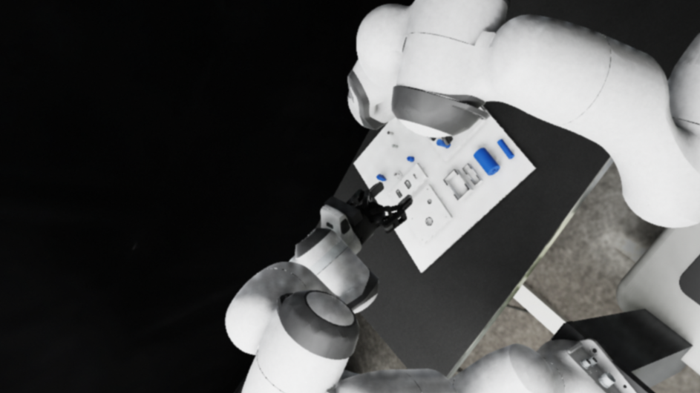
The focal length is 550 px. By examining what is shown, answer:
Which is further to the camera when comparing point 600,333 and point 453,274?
point 453,274

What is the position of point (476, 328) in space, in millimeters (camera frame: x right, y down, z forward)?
(291, 303, 1276)

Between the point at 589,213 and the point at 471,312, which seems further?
the point at 589,213

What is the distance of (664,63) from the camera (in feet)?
3.471

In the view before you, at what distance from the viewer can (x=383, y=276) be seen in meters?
1.478

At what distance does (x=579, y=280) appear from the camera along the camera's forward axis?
1.885 metres

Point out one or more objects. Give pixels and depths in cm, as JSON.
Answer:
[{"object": "large blue cylinder", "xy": [489, 162], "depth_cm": 125.1}]

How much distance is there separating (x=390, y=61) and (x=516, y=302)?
1531 mm

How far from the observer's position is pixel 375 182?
4.985ft

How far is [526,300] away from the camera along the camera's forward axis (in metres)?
1.974

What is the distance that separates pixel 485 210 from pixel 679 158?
646 millimetres

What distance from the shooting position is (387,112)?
105.3 centimetres

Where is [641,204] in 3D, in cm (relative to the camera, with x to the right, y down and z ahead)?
(36.3, 1.0, 69.6)

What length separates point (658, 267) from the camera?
1.525 meters

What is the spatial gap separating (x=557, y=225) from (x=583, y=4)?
468 mm

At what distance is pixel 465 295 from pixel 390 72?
0.727 m

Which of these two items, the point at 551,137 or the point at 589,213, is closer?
the point at 551,137

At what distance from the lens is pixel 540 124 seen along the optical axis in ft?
3.991
